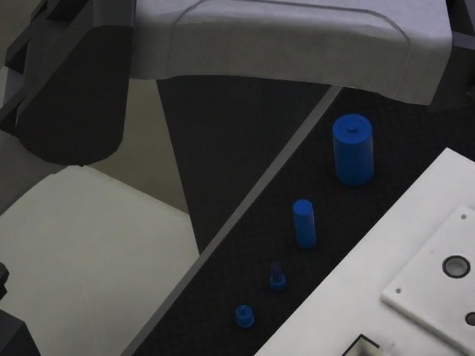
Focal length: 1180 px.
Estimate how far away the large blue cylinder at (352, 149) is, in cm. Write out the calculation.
True size ≈ 3.3 cm
Edge pixels: (334, 150), (372, 149)
Apparent size = √((372 − 334)² + (150 − 149)²) = 38 px
Depth = focal length × true size / apparent size = 1180 × 3.3 / 38 = 102.5 cm
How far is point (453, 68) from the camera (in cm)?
67.4
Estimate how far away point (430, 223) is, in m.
0.98
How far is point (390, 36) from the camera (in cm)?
66.3
